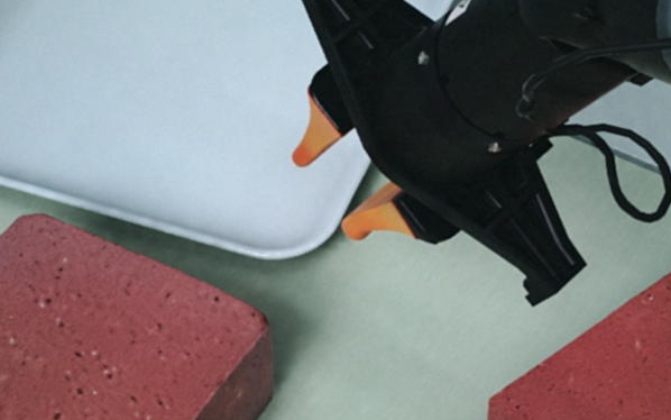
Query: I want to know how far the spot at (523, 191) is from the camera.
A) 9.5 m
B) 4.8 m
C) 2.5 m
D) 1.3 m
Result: D
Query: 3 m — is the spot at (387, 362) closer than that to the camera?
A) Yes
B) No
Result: A
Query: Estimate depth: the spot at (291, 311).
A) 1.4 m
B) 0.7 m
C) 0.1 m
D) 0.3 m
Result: A
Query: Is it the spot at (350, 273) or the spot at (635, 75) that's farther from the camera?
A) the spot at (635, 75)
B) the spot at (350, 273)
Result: B
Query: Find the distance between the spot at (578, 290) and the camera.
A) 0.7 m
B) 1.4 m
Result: B
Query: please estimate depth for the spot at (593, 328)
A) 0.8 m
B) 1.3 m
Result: B
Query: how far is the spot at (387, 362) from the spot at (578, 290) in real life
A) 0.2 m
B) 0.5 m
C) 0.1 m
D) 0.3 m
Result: C
